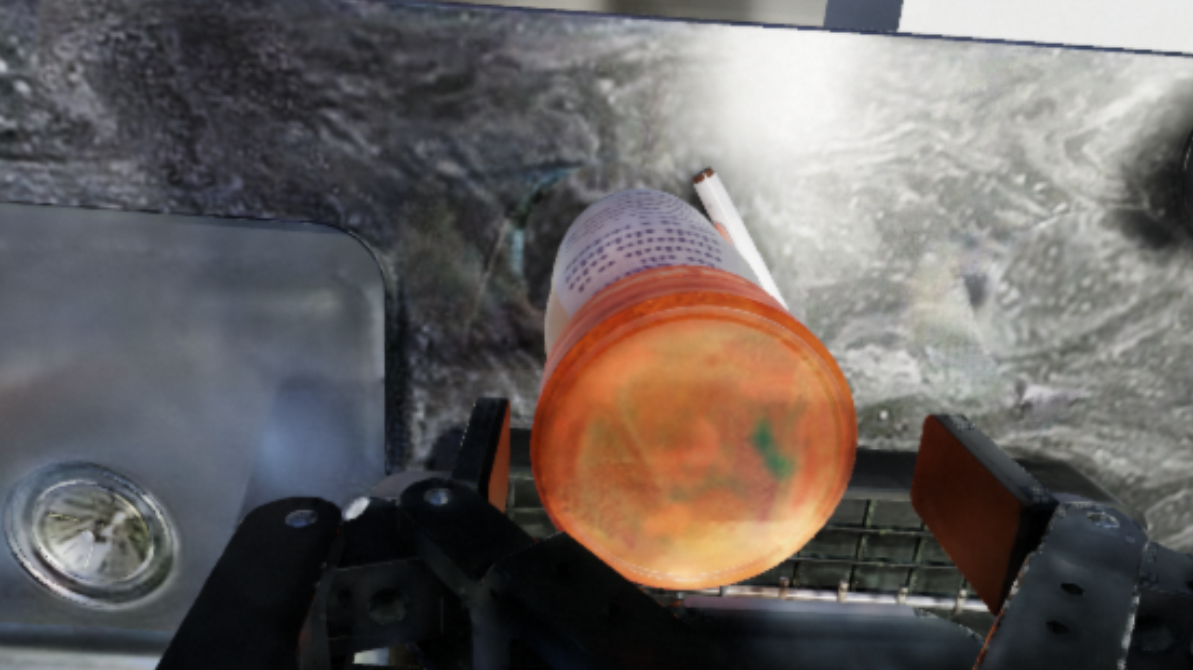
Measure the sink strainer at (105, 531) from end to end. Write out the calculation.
True size ≈ 8.5 cm
Opposite edges: (32, 531), (149, 531)
Size in pixels = 149 − 32 = 117 px
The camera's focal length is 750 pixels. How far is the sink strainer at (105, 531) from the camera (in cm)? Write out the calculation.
Distance from the camera = focal length × true size ÷ size in pixels = 750 × 8.5 ÷ 117 = 54.5 cm
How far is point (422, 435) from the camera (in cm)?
35.4
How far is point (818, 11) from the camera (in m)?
1.047
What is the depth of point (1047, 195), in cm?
31.3
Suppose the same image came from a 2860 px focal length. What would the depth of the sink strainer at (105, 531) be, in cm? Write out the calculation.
Distance from the camera = focal length × true size ÷ size in pixels = 2860 × 8.5 ÷ 117 = 207.8 cm
